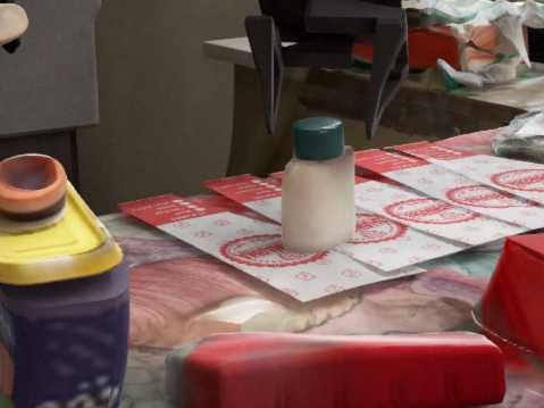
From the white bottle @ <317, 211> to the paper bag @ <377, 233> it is 7.3 centimeters.
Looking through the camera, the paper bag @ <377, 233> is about 81.4 centimeters away.
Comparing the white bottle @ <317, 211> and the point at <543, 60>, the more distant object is the point at <543, 60>.
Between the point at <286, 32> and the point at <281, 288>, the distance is 22.4 centimeters.
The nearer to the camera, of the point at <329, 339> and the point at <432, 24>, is the point at <329, 339>.
